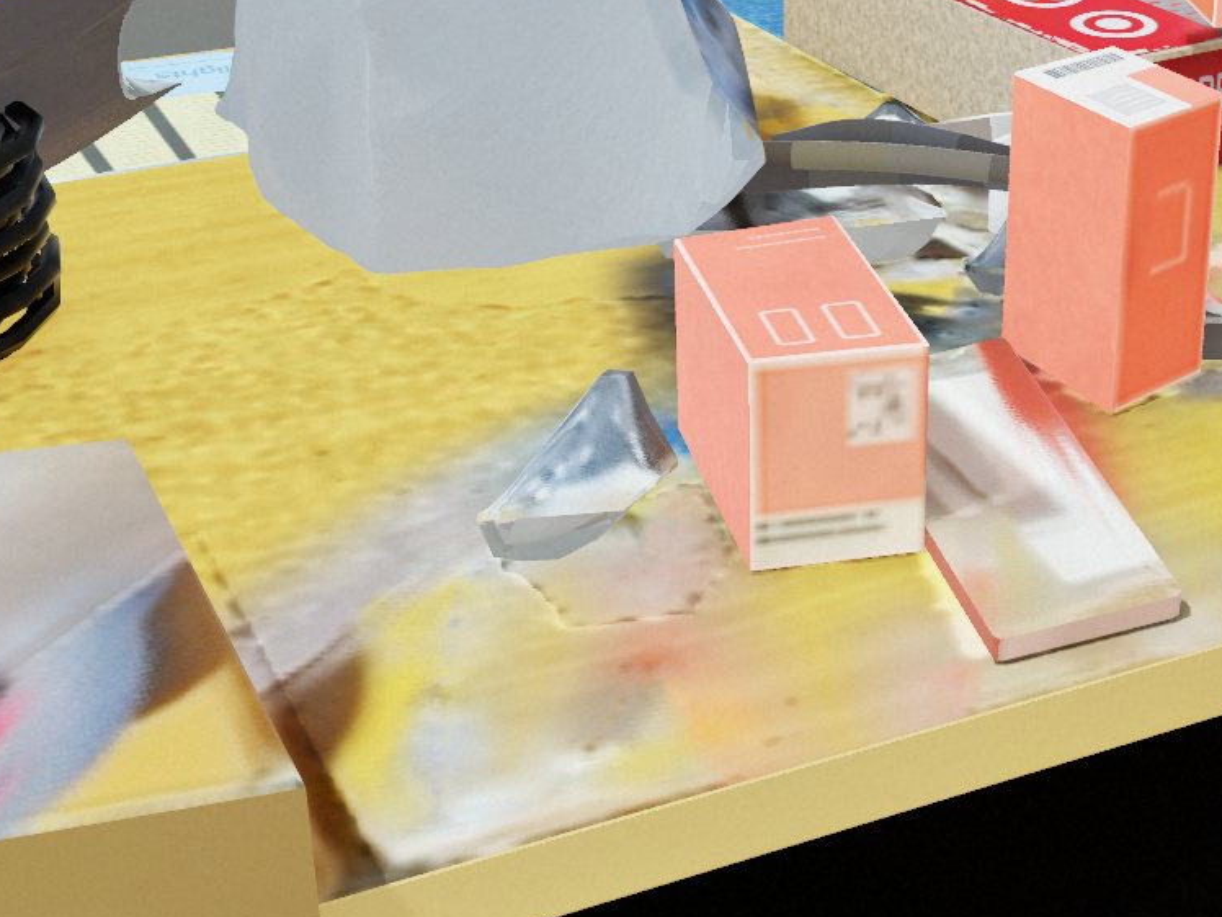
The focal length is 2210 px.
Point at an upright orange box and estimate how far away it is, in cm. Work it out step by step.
Pixel: (1129, 237)
Endpoints: (1103, 408), (1120, 49)
Apparent size = sqrt((1120 - 1103)^2 + (408 - 49)^2) = 359 px
Real size: about 11.1 cm
Distance = focal length * real size / apparent size = 2210 * 11.1 / 359 = 68.3 cm
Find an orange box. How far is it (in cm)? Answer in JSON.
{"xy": [773, 406], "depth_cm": 55.4}
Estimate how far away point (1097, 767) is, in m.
0.56
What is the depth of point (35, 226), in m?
0.68
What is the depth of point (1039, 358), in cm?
68.2
